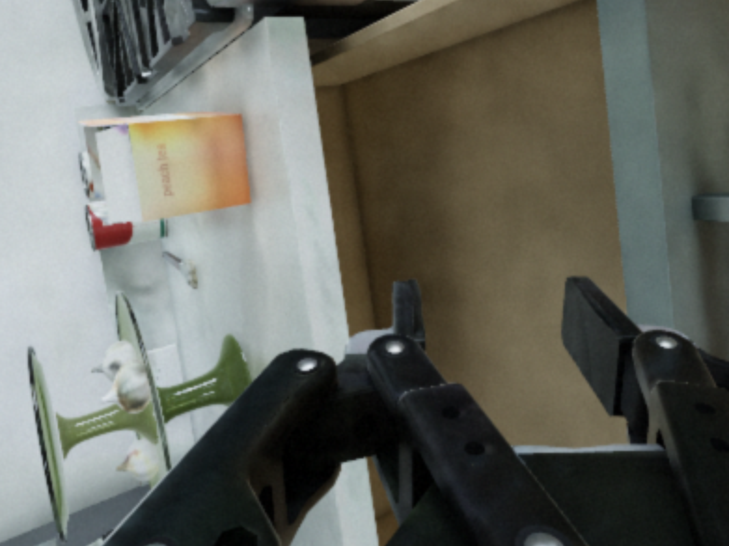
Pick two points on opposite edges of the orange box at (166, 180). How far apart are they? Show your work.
Physical size ~ 9.3 cm
Endpoints: (160, 115), (170, 217)
Apparent size = sqrt((170 - 160)**2 + (217 - 115)**2) = 102 px
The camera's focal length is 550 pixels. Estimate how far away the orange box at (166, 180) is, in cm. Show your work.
Depth = focal length * physical size / apparent size = 550 * 9.3 / 102 = 50.1 cm
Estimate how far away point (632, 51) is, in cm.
23.9
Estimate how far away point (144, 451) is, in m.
0.647
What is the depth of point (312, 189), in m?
0.472
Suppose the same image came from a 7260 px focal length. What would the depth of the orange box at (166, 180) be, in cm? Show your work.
Depth = focal length * physical size / apparent size = 7260 * 9.3 / 102 = 661.9 cm
